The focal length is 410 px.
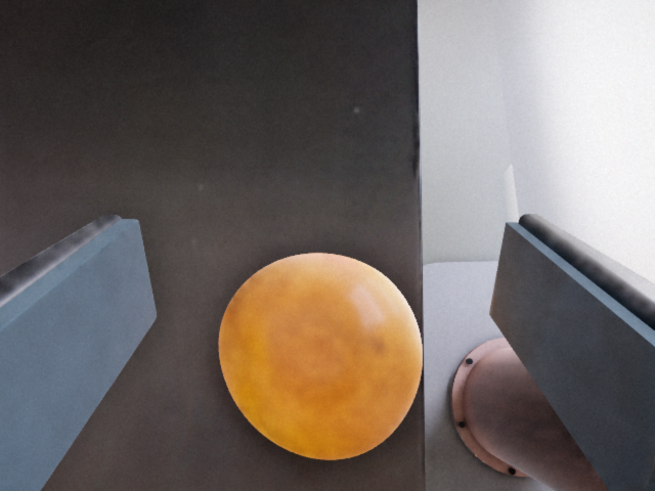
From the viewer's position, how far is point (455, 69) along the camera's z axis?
87.5 cm

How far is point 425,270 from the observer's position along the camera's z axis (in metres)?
0.730

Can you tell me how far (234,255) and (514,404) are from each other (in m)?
0.485

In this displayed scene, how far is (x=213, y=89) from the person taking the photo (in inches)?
5.15

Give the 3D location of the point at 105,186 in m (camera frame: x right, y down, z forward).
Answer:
(-0.066, -0.017, 0.122)

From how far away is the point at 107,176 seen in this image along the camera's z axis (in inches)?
4.82

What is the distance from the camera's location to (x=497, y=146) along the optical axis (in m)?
0.828

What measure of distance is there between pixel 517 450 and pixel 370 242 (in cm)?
49.5

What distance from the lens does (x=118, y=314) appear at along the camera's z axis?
0.068 meters

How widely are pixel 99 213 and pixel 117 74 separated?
4.7 cm

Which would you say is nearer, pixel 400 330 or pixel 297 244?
pixel 400 330

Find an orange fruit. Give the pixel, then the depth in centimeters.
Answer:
(330, 399), 7.5 centimeters

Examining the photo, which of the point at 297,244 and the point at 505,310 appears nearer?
the point at 505,310

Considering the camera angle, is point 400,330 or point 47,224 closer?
point 400,330

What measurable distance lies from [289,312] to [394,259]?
47mm

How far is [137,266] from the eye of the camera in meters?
0.075

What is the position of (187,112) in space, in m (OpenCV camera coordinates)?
(-0.044, -0.042, 0.129)

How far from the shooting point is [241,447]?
104 millimetres
